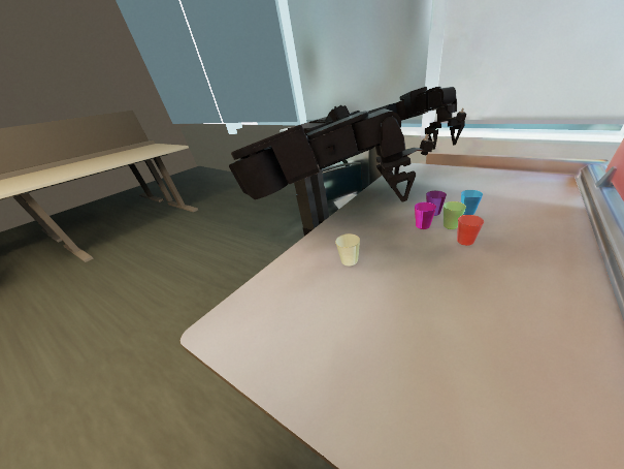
Measure the straight-line distance from the spot at pixel (542, 267) to the spot at pixel (269, 351).
(1) 0.77m (2) 0.54m
(1) 0.77m
Measure the straight-line distance from the cream plastic cup seen at (352, 244) to the red plastic cup seen at (463, 232).
(1) 1.36m (2) 0.18m (3) 0.70m (4) 0.36m
(4) 0.36m
Measure the straight-line distance from the spot at pixel (514, 341) to the spot at pixel (278, 254).
(1) 1.08m (2) 1.91m (3) 5.94m (4) 3.37m
(2) 1.91m
Measure the straight-line distance from the spot at pixel (445, 112) to the spot at pixel (593, 381).
(1) 0.93m (2) 2.02m
(1) 0.93m
Need depth of the red plastic cup seen at (463, 232) from the camera.
(1) 0.71m (2) 7.20m (3) 3.32m (4) 1.53m
(1) 0.71m
